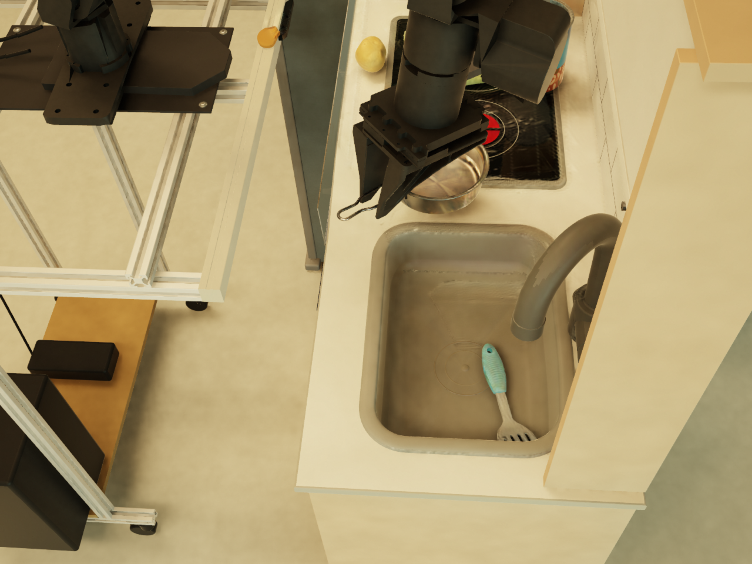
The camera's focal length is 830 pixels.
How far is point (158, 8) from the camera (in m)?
1.04
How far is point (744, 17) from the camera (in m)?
0.32
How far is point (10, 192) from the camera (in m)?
1.35
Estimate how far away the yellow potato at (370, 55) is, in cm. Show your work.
Physical size: about 3.7 cm
Edges: (360, 66), (383, 43)
Size in pixels = sqrt((383 - 360)^2 + (66 - 43)^2) = 33 px
Distance = focal length * physical size / size in pixels = 830 * 3.7 / 33 = 93.1 cm
